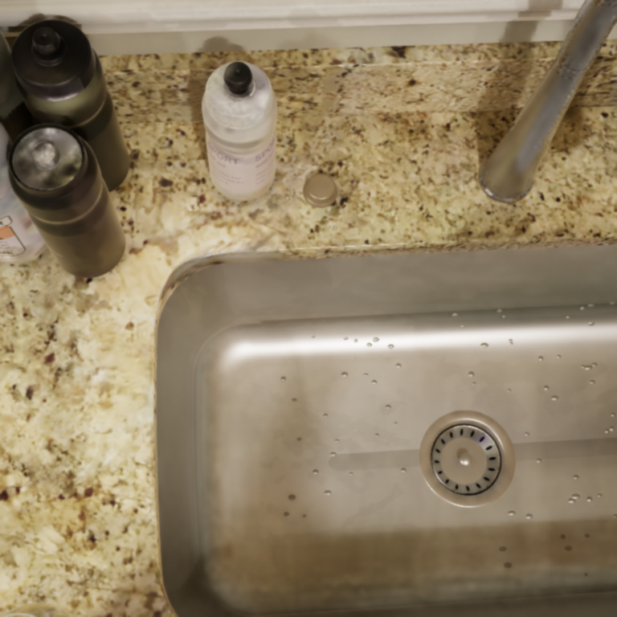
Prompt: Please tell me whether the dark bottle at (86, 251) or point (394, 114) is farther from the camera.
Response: Point (394, 114) sits farther back.

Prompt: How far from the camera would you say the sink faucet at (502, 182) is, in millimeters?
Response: About 970 mm from the camera.

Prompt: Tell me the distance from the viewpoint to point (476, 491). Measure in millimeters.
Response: Around 1126 mm.

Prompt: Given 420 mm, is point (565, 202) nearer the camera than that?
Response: no

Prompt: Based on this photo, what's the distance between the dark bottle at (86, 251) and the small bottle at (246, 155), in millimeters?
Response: ~171 mm

